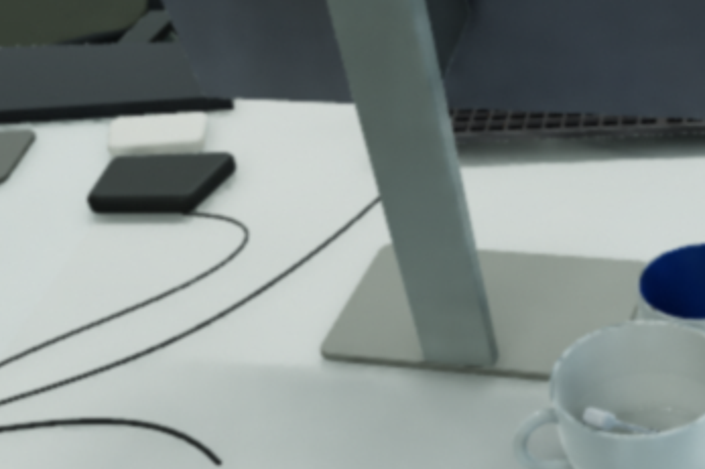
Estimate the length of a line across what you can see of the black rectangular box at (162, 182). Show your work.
Actual size ≈ 12.9 cm
Edge pixels: (98, 182), (225, 182)
Size in pixels = 225 - 98 = 127 px
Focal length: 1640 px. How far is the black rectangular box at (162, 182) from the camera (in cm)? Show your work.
Depth = focal length * actual size / size in pixels = 1640 * 12.9 / 127 = 166.6 cm
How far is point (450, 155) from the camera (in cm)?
121.5
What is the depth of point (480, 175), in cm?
161.3
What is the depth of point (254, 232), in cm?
158.1
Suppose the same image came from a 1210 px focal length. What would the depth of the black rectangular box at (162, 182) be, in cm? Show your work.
Depth = focal length * actual size / size in pixels = 1210 * 12.9 / 127 = 122.9 cm
